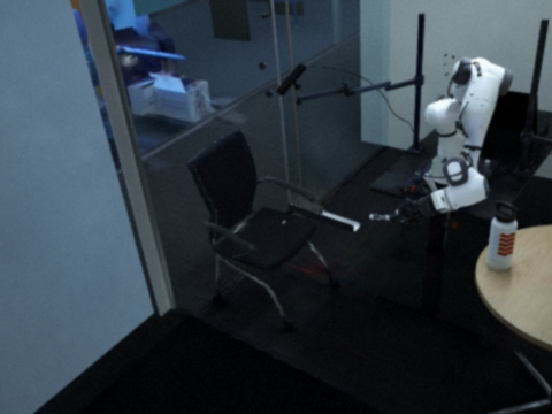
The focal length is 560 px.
Prompt: How do the mesh back chair at column 230, row 175 and the white water bottle at column 501, row 243 compare, which is closer to the camera?
[A] the mesh back chair
[B] the white water bottle
Response: [B] the white water bottle

Prompt: Tell me the distance from the camera to pixel column 380, row 372.
[A] 1.89 metres
[B] 4.02 metres
[C] 2.76 metres
Response: [C] 2.76 metres

Prompt: Find the depth of pixel column 523, row 237.
[A] 0.88 metres
[B] 4.04 metres
[C] 2.43 metres
[D] 1.47 metres
Response: [C] 2.43 metres

Prompt: Pixel column 432, row 320 is how far from the camera?
[A] 3.02 metres
[B] 1.87 metres
Response: [A] 3.02 metres

Prompt: how far the white water bottle at column 501, row 243 from pixel column 469, row 189
[A] 0.34 metres
[B] 0.17 metres
Response: [A] 0.34 metres

